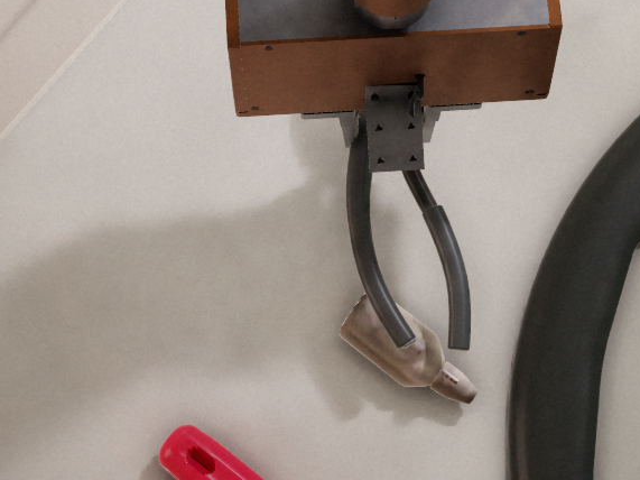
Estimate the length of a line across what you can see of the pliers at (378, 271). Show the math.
Physical span ≈ 11.1 cm
Edges: (350, 142), (395, 347)
Apparent span = sqrt((395 - 350)^2 + (347 - 142)^2) = 210 px
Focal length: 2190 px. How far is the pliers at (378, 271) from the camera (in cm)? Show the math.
Distance = focal length * physical span / apparent span = 2190 * 11.1 / 210 = 115.8 cm
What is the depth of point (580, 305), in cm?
117.8
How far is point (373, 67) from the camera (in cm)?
104.1
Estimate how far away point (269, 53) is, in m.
1.018
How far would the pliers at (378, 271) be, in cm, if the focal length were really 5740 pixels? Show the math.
Distance = focal length * physical span / apparent span = 5740 * 11.1 / 210 = 303.4 cm
